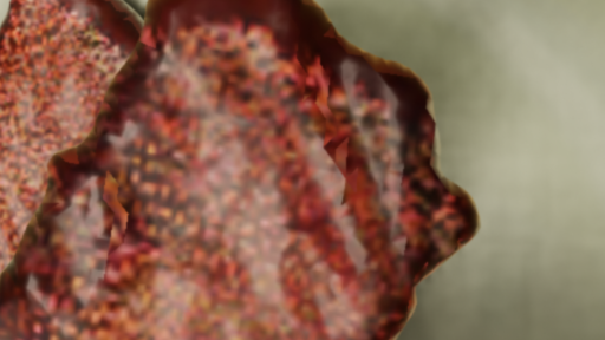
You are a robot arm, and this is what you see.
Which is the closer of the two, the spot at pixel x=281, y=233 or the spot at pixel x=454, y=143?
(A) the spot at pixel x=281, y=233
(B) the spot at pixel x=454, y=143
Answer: (A) the spot at pixel x=281, y=233
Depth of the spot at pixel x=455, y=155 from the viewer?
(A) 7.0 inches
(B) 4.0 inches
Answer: (A) 7.0 inches
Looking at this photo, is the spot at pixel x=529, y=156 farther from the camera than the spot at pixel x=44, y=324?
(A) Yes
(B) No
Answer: (A) Yes
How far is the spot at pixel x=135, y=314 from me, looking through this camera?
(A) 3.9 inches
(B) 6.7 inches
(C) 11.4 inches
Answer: (A) 3.9 inches
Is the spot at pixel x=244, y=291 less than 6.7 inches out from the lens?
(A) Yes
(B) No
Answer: (A) Yes
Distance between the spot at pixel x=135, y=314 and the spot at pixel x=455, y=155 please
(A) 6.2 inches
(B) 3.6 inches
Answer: (B) 3.6 inches
